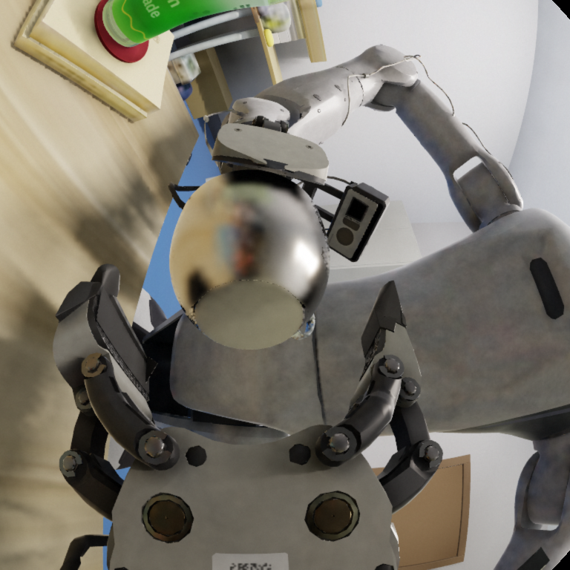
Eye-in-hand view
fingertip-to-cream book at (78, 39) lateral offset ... Left 14.4cm
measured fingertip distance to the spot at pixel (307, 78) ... 35.1cm
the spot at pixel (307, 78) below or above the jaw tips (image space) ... Above
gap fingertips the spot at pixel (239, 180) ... 4.7cm
